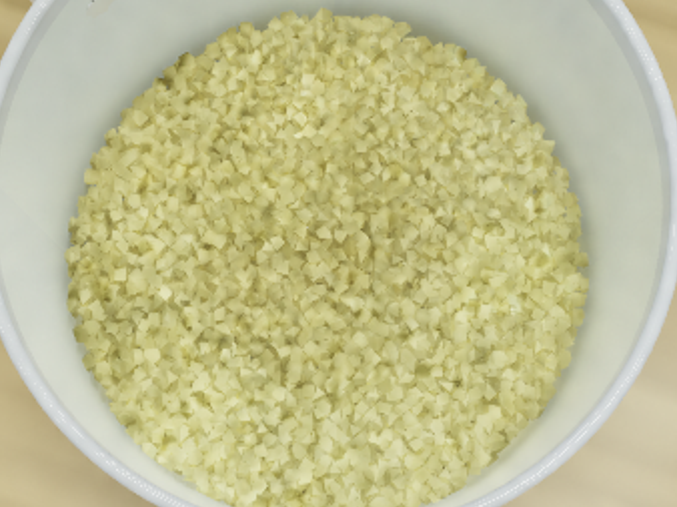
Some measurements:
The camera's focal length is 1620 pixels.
Which is farther away in this picture, the point at (183, 123) or the point at (521, 477)?
The point at (183, 123).
How far does the camera sit from the point at (405, 147)? Round it.
Around 21 cm.
Depth of the point at (97, 39) from the viewer? Round it.
Around 18 cm.
For this image, determine the depth of the point at (125, 435). Round it.
Around 20 cm.
Please determine how far apart the point at (595, 243) and the point at (521, 477) are. Round it.
Around 5 cm.
depth from camera for the point at (465, 363)
Round it.
Around 20 cm.
distance from camera to the point at (595, 243)? Round it.
Around 20 cm.
